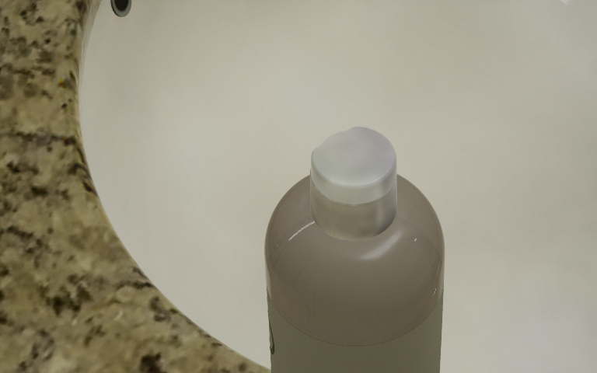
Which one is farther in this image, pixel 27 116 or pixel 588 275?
pixel 588 275

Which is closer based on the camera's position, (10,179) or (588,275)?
(10,179)

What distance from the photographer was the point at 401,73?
1.04 metres

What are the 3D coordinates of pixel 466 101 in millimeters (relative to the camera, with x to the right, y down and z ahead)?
(83, -42, 1038)

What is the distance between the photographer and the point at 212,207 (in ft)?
3.14

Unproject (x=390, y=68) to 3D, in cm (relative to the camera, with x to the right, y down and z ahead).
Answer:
(4.5, -5.8, 103.8)

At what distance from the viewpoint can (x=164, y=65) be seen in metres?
0.98

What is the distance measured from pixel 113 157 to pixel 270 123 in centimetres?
9.5

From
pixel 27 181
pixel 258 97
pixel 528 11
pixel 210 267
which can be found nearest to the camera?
pixel 27 181

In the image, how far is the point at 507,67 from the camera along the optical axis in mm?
1053

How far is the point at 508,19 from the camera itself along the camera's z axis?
1.07 meters

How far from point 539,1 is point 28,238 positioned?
361 mm

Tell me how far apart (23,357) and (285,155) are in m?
0.24

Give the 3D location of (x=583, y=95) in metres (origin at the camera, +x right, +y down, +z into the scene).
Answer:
(0.142, -0.045, 1.050)

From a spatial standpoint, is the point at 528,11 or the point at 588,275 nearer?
the point at 588,275

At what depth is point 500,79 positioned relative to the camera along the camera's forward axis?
104.9 cm

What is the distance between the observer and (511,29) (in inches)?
41.87

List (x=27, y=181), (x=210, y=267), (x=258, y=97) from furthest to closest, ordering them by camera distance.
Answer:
1. (x=258, y=97)
2. (x=210, y=267)
3. (x=27, y=181)

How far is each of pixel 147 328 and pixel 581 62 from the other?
0.36 m

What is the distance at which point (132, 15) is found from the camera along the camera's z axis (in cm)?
97.2

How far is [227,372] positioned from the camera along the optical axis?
2.536 feet

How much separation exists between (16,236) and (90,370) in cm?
7.2

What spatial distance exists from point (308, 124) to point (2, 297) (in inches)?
9.80
